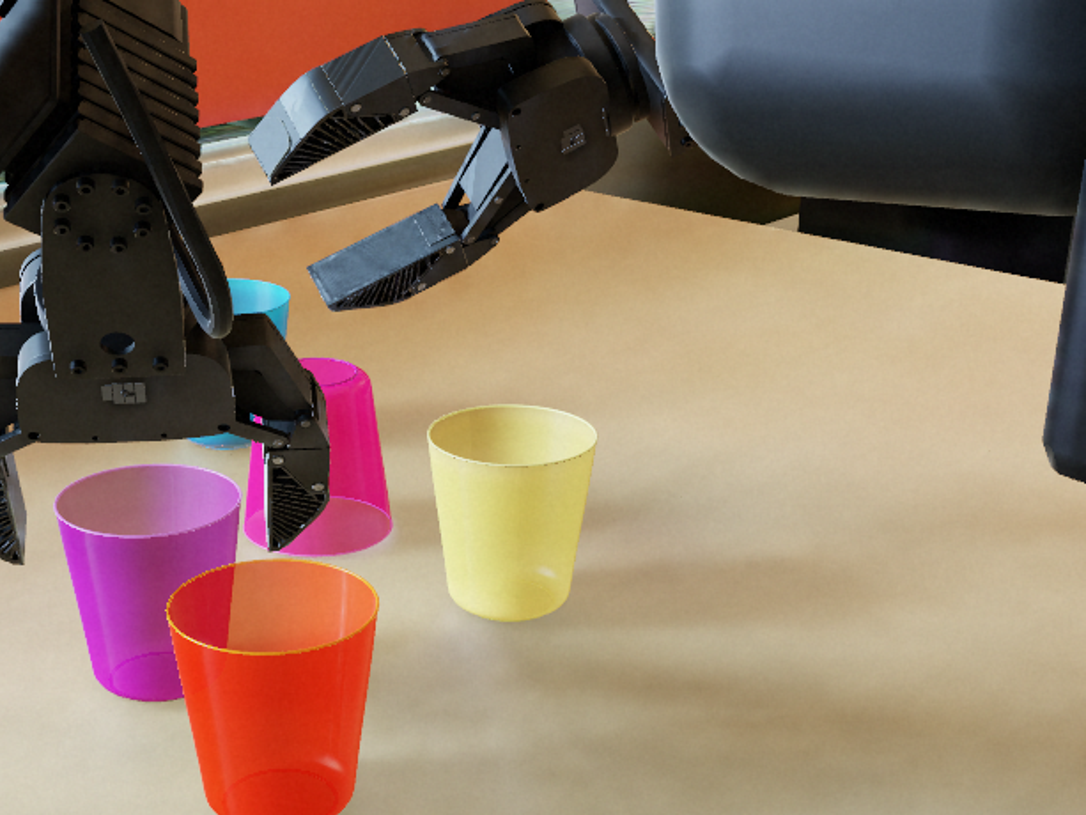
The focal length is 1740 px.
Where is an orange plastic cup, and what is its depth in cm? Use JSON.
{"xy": [293, 688], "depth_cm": 61.0}
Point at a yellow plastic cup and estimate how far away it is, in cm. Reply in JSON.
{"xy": [496, 548], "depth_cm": 78.2}
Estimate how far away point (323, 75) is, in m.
0.723
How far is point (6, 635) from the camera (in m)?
0.799
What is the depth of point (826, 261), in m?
1.381
